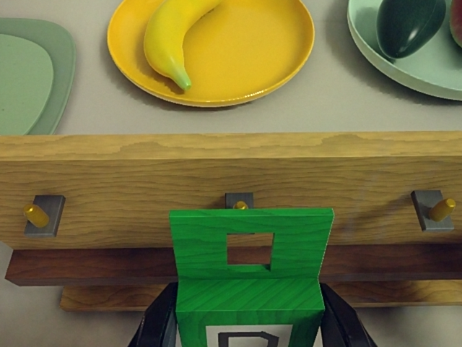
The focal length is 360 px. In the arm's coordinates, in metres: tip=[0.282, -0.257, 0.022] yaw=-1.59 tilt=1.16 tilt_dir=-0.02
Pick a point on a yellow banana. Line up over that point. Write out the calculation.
Yellow banana: pixel (172, 14)
Going straight down, the gripper lands at: (239, 333)
Gap right in the image: about -0.060 m
Gap up in the image: about 0.266 m
Image right, in the arm's axes = (cos(yaw), sin(yaw)) = (cos(-1.59), sin(-1.59)) = (-0.019, -1.000)
Image up, in the arm's axes = (-sin(yaw), cos(yaw)) = (1.000, -0.019)
Move = gap right * image right + gap up * image up = -0.060 * (-0.019, -1.000) + 0.266 * (1.000, -0.019) = (0.267, 0.055) m
Goal = tip + move = (0.282, -0.257) + (0.267, 0.055) = (0.549, -0.202) m
Length of the move = sqrt(0.267^2 + 0.055^2) = 0.273 m
Lined up to begin with (within 0.02 m)? 0.273 >= 0.02, so no
